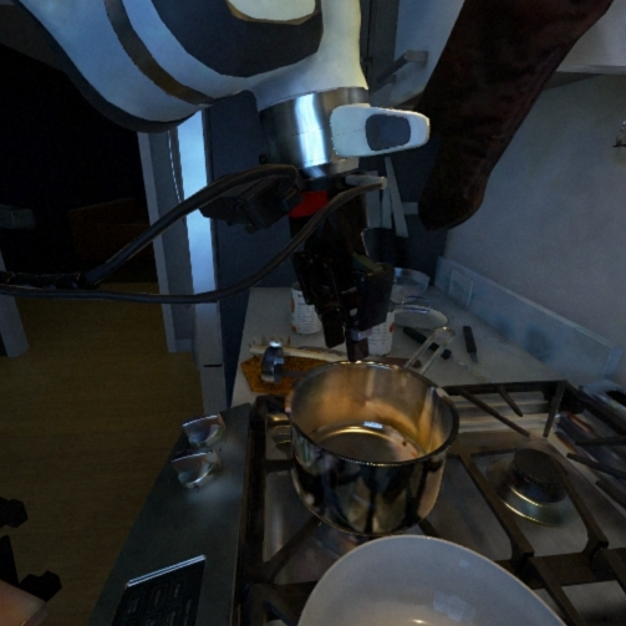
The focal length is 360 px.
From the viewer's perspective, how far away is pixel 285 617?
28.3cm

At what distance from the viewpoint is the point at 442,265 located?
3.937 ft

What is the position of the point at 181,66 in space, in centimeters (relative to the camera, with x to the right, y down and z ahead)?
(-7.3, -13.6, 20.0)

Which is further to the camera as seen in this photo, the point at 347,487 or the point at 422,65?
the point at 422,65

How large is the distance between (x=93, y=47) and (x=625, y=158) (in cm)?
75.5

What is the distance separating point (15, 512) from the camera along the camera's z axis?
0.379 m

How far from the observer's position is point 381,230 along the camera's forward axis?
115.8 centimetres

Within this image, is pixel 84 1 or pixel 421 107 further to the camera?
pixel 421 107

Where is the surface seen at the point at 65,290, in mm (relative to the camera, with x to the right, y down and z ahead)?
(-107, -10, 157)

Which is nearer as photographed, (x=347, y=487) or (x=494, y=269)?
(x=347, y=487)

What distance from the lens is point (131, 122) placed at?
28.1 cm

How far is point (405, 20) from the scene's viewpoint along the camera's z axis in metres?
0.674

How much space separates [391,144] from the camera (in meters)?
0.261

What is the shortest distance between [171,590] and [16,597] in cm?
16.2

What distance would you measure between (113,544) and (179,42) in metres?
1.615

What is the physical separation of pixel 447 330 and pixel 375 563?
1.073 ft

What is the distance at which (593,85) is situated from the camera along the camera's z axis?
2.155ft

